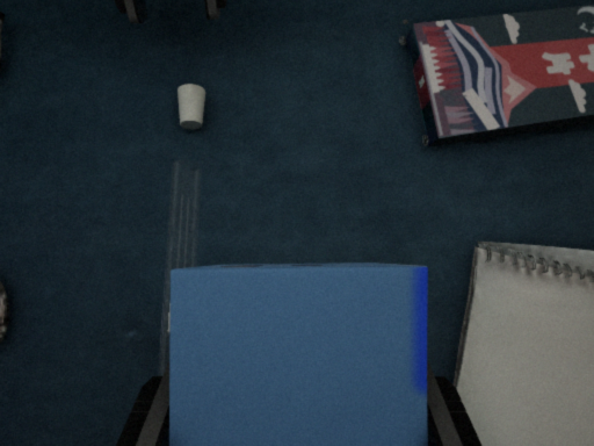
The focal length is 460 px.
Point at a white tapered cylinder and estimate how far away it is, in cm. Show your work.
Position in the image: (192, 116)
Opposite edges: (191, 83), (191, 128)
Span in pixels = 128 - 83 = 45 px
True span ≈ 3.1 cm
Depth = focal length · true span / span in pixels = 460 · 3.1 / 45 = 31.7 cm
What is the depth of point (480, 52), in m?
0.337
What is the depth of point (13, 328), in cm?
29.1
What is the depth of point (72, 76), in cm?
34.8
